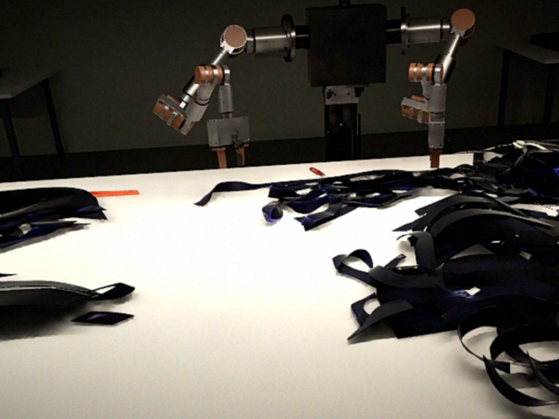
The 3D distance between the dark strap at (206, 198) and the dark fabric scraps at (72, 291) comes to 2.3ft.
The dark fabric scraps at (72, 291) appears at a camera distance of 4.6ft.
In the real scene, the point at (494, 319) and the point at (326, 370) are separated by 1.3ft, point to point.
